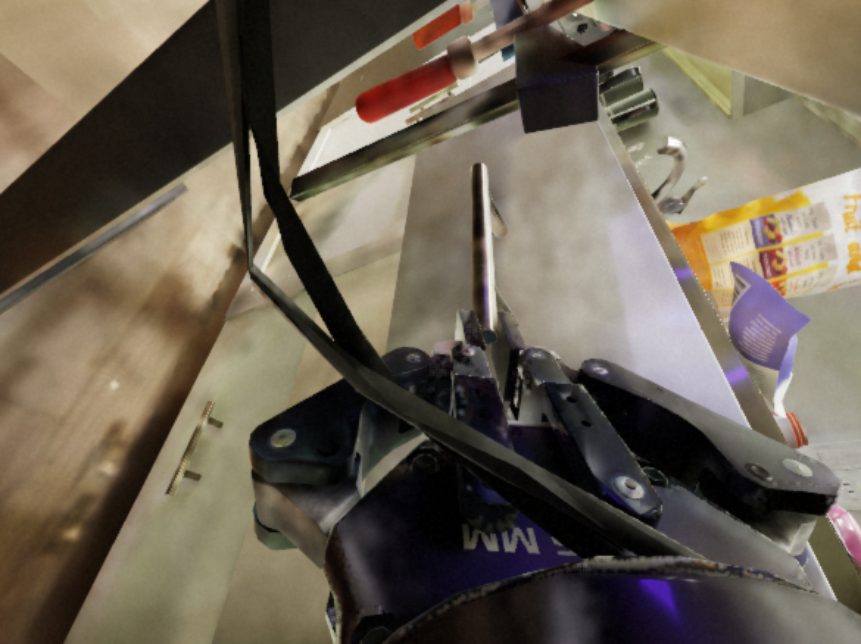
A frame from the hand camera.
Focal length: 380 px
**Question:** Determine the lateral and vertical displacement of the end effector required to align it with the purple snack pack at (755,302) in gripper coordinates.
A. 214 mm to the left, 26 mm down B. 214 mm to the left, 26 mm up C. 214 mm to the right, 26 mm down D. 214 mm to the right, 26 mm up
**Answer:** C.

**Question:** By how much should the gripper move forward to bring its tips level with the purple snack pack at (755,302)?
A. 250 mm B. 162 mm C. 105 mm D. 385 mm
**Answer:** C.

